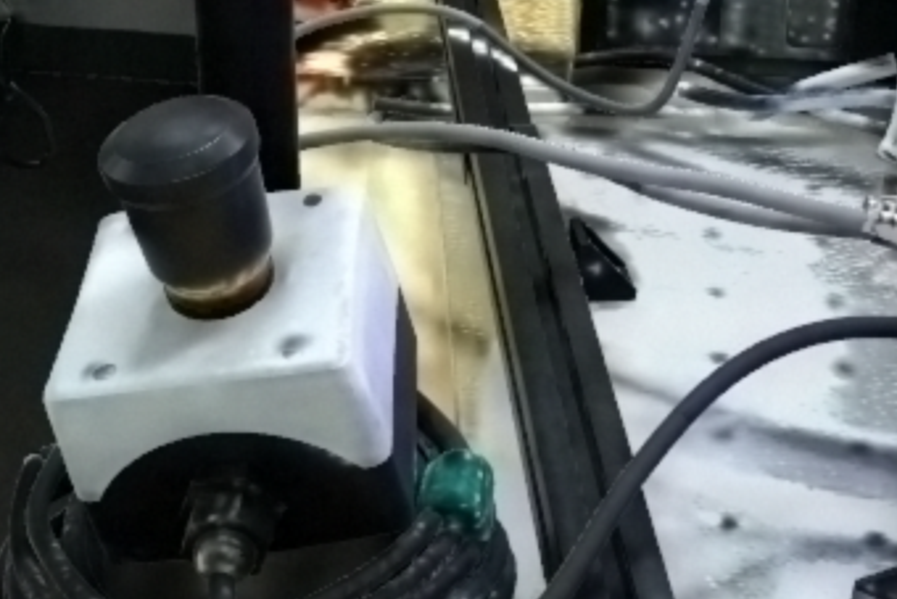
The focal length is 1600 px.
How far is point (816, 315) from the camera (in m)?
0.535
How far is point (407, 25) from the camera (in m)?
0.741
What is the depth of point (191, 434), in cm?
37.5
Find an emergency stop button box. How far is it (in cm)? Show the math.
Position in the image: (180, 331)
Edges: (149, 108), (287, 551)
Span in pixels = √((287 - 149)² + (551 - 108)²) = 464 px
Actual span ≈ 11.4 cm
Depth = focal length × actual span / span in pixels = 1600 × 11.4 / 464 = 39.3 cm
